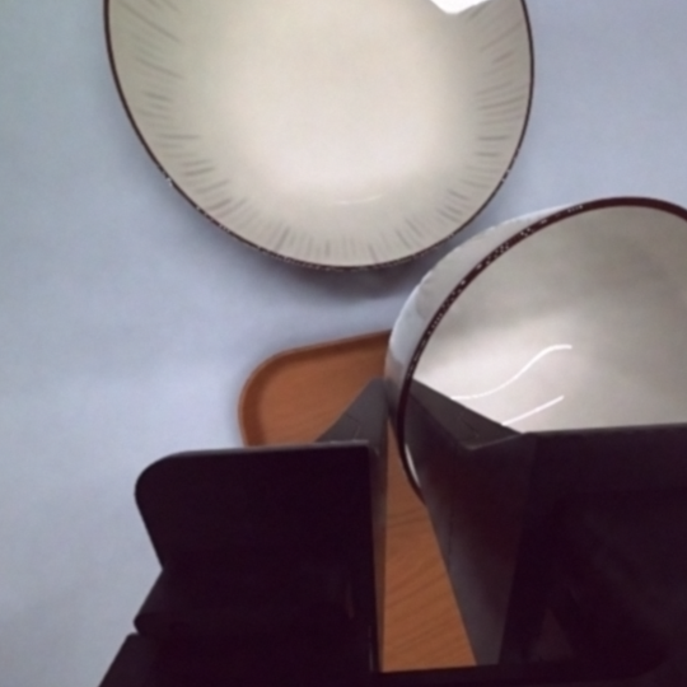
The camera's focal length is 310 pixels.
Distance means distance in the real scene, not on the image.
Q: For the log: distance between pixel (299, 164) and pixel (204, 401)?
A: 131 millimeters
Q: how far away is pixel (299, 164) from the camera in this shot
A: 154 millimeters
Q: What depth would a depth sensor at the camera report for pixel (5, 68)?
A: 150 millimeters
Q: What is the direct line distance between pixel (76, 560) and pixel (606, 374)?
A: 277 millimeters
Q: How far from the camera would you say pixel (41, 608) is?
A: 169 millimeters
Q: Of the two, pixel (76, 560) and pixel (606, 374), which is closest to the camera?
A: pixel (606, 374)
